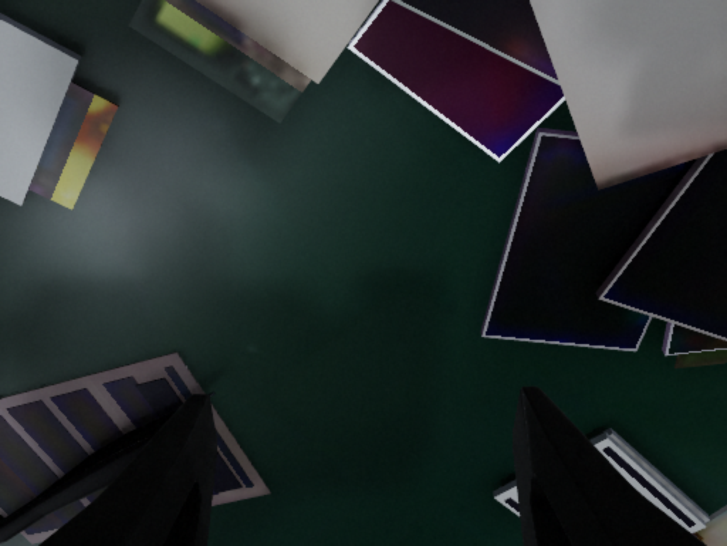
**What's the spatial distance between the rectangular panel at <683, 498> and the spot at <692, 324>, in mm? Write numbers in words.**
Eighty-five millimetres.

**I'm trying to figure out if the rectangular panel at <683, 498> or the spot at <183, 273> is closer to the camera. Which?**
The spot at <183, 273>.

**Need depth of the spot at <244, 68> from the camera. In mm, please. Write numbers in words.**
One hundred sixty-five millimetres.

**Straight-line distance, the spot at <236, 145> to the spot at <344, 521>, in mm? Write numbers in words.**
One hundred fifty-two millimetres.

**Find the depth of the spot at <381, 350>. In mm, please. Write numbers in words.**
Two hundred eighteen millimetres.

